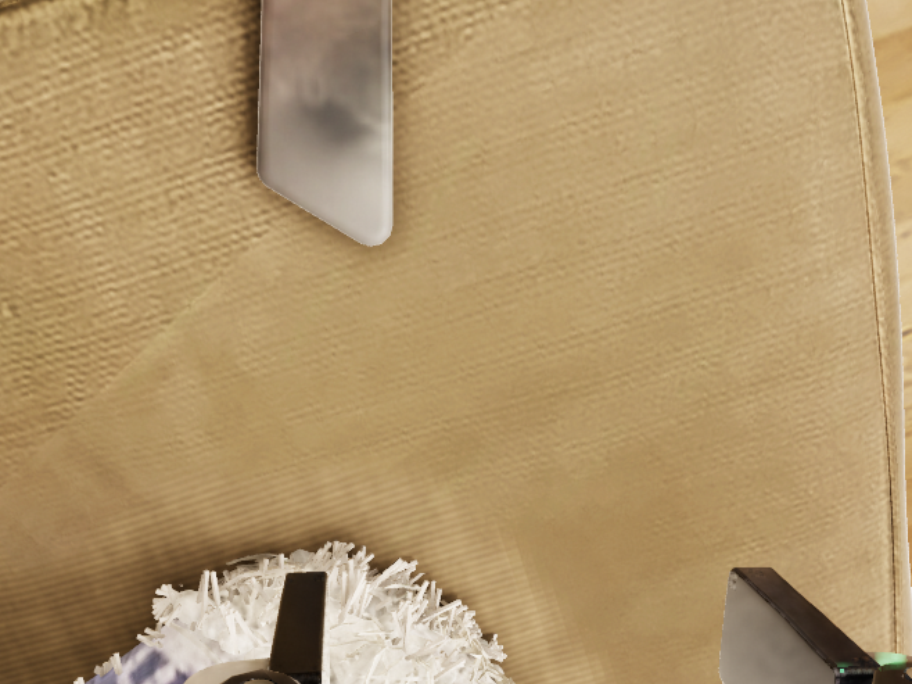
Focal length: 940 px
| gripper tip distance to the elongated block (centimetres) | 23 |
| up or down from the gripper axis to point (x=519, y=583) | down |
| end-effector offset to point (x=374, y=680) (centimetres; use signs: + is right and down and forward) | -2, 12, 19 |
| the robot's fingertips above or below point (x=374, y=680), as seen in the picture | above |
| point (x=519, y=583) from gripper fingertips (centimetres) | 26 |
